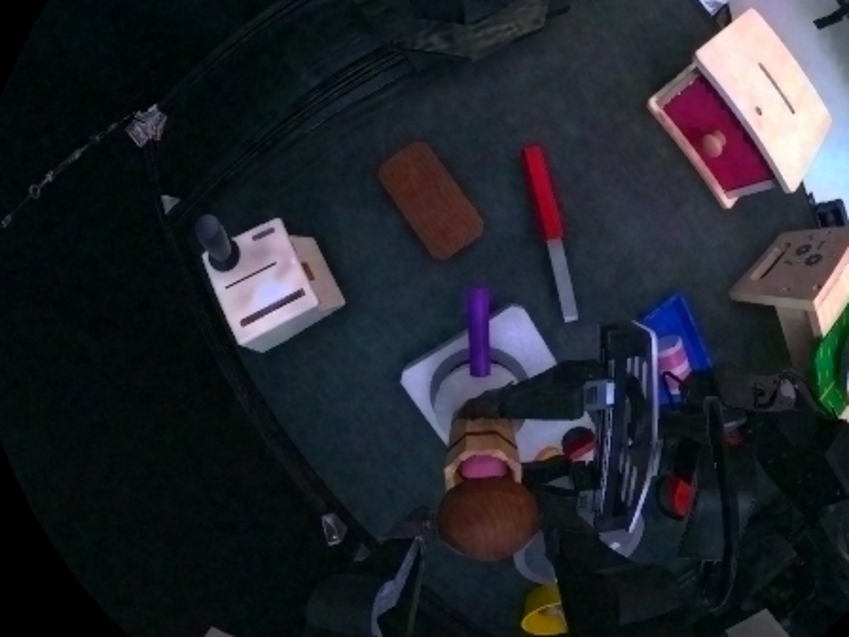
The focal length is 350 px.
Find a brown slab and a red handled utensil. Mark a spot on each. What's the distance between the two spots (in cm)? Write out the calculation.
Brown slab: pixel (423, 182), depth ≈ 31.2 cm
Red handled utensil: pixel (556, 253), depth ≈ 31.2 cm
Gap in the image plane ≈ 13.8 cm
Depth gap = 31.2 − 31.2 = 0.0 cm
Distance = √(gap in the image plane² + depth gap²) = √(13.8² + 0.0²) = 13.8 cm
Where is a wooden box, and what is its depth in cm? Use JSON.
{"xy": [751, 105], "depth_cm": 20.9}
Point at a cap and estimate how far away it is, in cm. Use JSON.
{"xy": [491, 531], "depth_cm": 10.9}
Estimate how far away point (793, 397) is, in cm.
16.2
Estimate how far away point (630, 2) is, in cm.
31.5
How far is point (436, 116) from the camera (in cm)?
31.8
